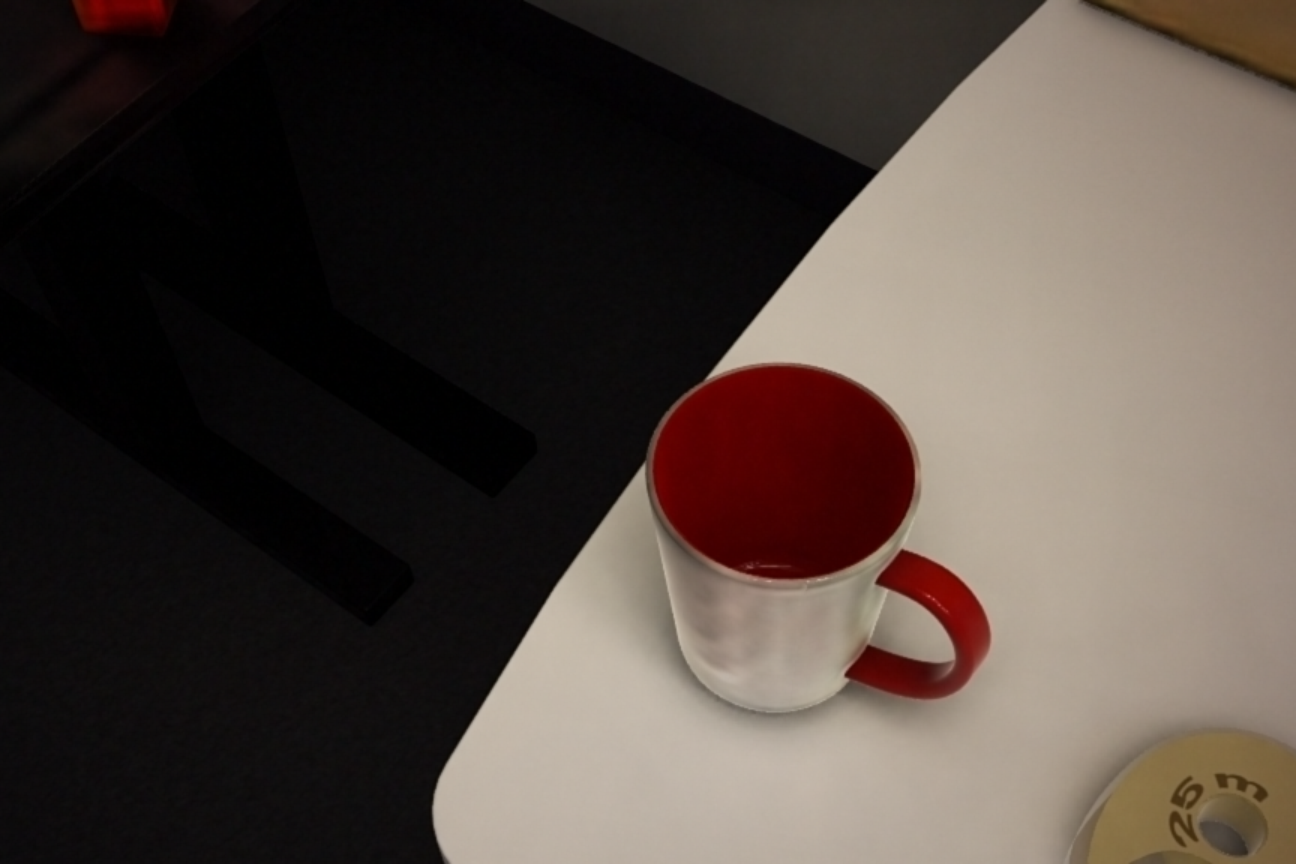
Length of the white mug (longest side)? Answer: 122 millimetres
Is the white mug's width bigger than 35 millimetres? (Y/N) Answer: Y
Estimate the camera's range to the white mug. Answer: 612 millimetres
